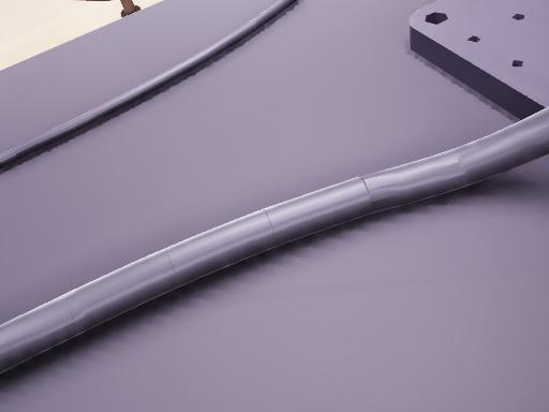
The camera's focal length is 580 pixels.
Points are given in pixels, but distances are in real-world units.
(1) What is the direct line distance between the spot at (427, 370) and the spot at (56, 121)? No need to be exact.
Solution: 22cm
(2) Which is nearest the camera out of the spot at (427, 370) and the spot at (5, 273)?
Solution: The spot at (427, 370)
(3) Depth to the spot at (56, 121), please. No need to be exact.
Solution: 30cm
